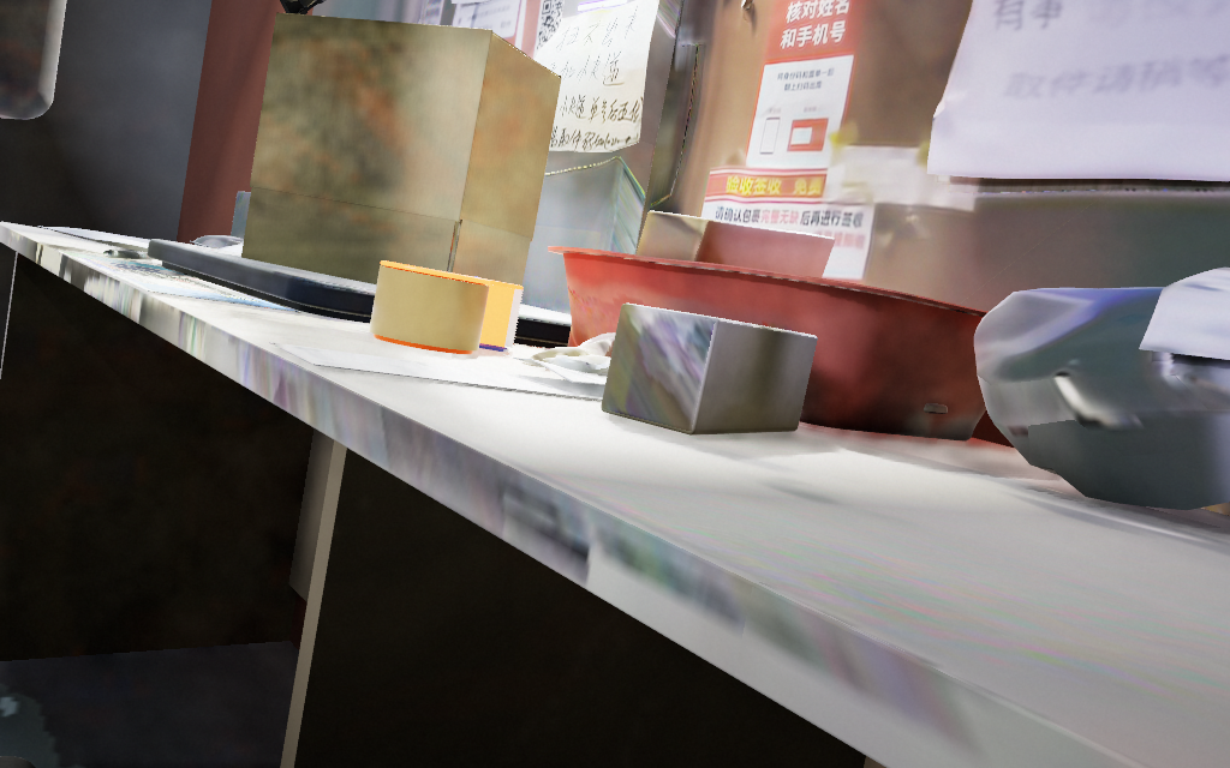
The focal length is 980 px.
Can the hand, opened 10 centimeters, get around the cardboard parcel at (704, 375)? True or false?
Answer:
true
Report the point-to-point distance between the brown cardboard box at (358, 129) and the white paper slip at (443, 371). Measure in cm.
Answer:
50.1 centimeters
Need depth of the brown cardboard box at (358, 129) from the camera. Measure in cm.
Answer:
97.2 centimeters
